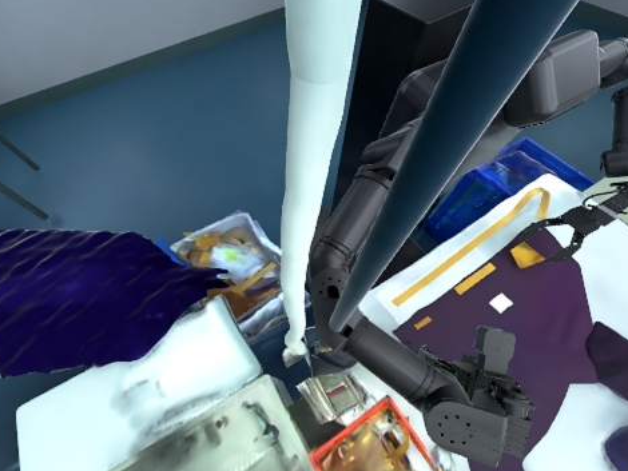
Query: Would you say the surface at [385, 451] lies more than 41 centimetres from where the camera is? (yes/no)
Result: Yes
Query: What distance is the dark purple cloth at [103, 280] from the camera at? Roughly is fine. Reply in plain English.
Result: The distance between the lens and the dark purple cloth at [103, 280] is 85 centimetres.
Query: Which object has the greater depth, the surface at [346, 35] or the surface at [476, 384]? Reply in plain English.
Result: When the surface at [346, 35] and the surface at [476, 384] are compared by camera distance, the farther is the surface at [476, 384].
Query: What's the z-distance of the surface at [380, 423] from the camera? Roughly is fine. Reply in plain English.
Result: Measured from the camera, the surface at [380, 423] is 69 centimetres away.
